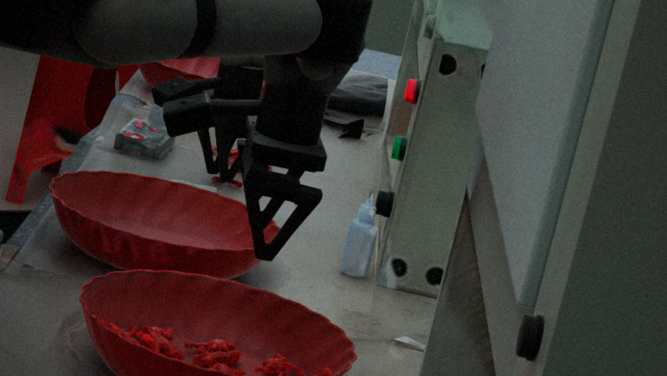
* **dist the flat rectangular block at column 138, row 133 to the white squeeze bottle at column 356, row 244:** 1.5 feet
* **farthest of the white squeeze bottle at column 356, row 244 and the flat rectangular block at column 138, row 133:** the flat rectangular block
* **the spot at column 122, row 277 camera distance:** 5.5 feet
